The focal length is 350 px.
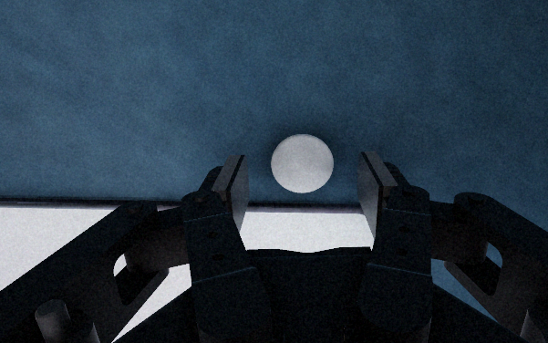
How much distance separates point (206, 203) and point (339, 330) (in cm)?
5.9

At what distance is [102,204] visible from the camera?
0.593 feet

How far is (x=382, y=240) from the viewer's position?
0.254 feet

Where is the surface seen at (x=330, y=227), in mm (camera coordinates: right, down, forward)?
(29, 29, 179)

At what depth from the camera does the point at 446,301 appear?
0.068 meters

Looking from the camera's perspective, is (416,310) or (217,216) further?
(217,216)

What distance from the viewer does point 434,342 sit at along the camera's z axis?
0.195 ft

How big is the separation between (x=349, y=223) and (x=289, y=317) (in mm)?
117

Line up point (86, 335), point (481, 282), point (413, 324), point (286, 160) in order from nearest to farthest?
1. point (413, 324)
2. point (86, 335)
3. point (481, 282)
4. point (286, 160)

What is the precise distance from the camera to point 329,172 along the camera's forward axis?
163 millimetres

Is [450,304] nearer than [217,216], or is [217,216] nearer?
[450,304]

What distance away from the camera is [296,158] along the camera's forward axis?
6.26 inches

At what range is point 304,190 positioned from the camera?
0.549 feet

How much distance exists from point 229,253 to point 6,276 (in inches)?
7.37

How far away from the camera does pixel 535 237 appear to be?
0.083 m

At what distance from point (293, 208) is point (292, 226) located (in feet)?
0.035

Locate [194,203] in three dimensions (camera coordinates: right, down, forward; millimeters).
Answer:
(-24, 10, 109)
